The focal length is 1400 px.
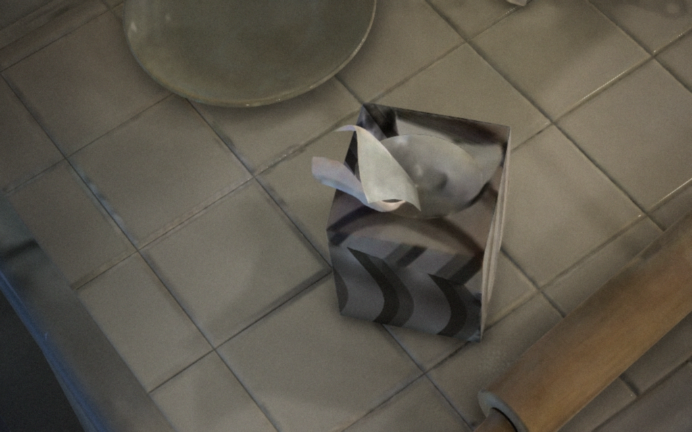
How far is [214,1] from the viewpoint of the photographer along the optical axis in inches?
48.05

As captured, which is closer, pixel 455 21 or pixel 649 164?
pixel 649 164

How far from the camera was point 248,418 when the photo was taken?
102.6 cm

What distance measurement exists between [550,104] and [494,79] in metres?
0.053

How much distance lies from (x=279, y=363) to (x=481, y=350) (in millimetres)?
152

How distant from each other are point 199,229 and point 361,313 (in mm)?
154

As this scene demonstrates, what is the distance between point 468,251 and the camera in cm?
94.2

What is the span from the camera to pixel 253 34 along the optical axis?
1.201 m

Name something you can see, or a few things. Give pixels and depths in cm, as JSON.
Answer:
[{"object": "rolling pin", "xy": [588, 366], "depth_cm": 97.8}, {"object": "striped tissue box", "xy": [378, 260], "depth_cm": 97.5}]

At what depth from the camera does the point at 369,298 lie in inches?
40.46

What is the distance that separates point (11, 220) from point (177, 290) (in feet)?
0.503

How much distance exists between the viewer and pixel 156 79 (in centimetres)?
115.0

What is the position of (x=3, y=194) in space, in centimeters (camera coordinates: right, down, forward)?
(-27.9, -1.7, 113.9)

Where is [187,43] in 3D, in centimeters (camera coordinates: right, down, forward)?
(-13.6, -14.8, 119.7)

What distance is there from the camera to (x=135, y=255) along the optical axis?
110.2cm

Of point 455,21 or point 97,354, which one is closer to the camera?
point 97,354

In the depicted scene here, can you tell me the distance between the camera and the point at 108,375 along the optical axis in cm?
104.7
